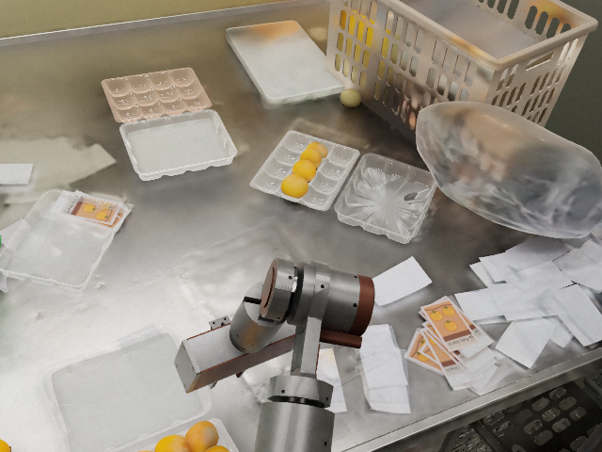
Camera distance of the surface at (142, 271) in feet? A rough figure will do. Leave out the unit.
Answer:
4
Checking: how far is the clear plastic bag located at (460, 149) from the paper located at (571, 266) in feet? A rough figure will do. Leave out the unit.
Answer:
1
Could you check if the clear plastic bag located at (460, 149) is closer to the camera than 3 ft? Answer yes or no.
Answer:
No
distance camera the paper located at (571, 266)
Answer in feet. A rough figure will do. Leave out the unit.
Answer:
4
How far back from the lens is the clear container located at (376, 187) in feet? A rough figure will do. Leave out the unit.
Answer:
5
